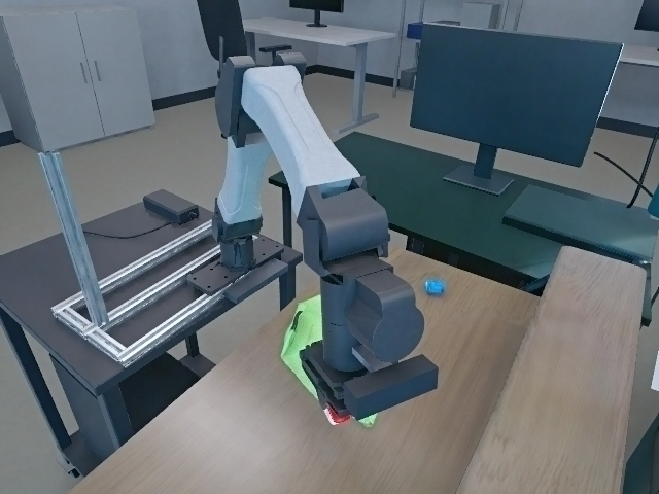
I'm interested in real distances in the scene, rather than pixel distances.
- Tell me the distance between the spot at pixel (584, 45) and the spot at pixel (233, 200).
- 103.5 centimeters
- Any idea how far the spot at pixel (622, 418) is from the spot at pixel (614, 246)?
- 78.8 centimeters
- Is it the spot at pixel (584, 45) or the spot at pixel (622, 418) that's closer to the camera?
- The spot at pixel (622, 418)
- I need the actual distance from the spot at pixel (285, 354) to the spot at pixel (203, 320), not the on-screen one.
- 17.8 centimeters
